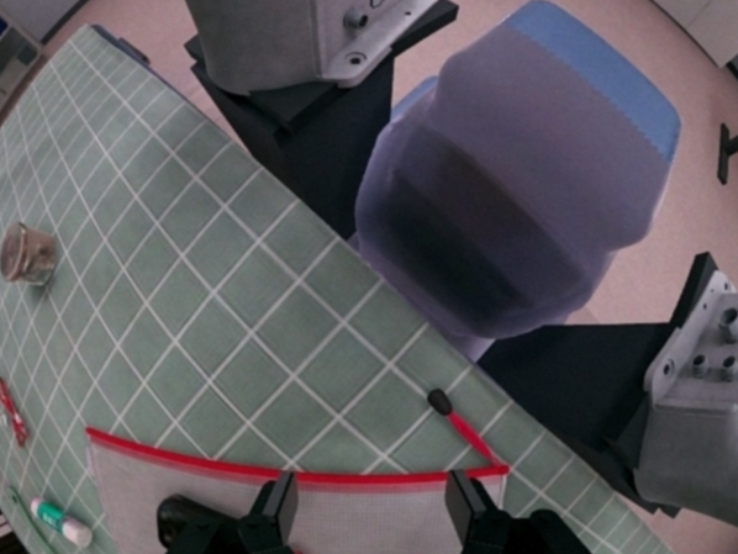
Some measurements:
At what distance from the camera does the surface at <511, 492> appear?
Approximately 181 millimeters.
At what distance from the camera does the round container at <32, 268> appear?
Approximately 182 millimeters.
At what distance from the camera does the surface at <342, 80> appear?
Approximately 204 millimeters.
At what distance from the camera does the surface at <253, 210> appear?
Approximately 210 millimeters.
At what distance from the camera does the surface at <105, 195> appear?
Approximately 216 millimeters.
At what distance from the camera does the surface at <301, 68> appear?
Approximately 192 millimeters.
